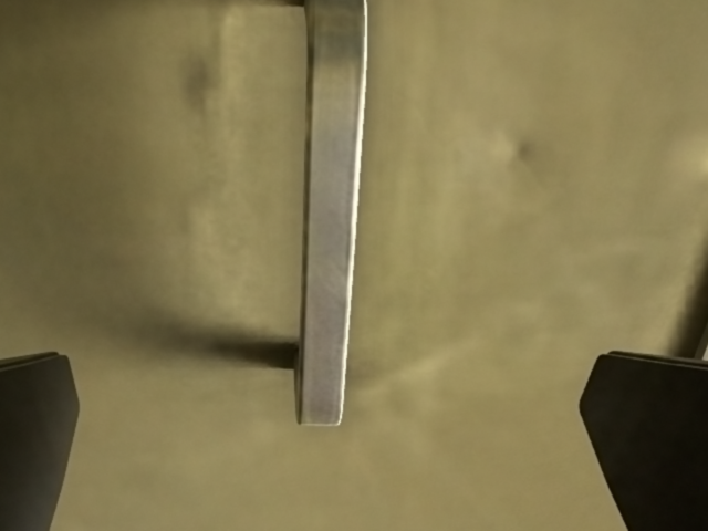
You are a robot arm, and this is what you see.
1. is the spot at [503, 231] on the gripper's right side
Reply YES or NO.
YES
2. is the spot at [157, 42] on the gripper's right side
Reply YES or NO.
NO
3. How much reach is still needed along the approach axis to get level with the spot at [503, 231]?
62 millimeters
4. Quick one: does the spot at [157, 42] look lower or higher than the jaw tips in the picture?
higher
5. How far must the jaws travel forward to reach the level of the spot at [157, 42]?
70 millimeters
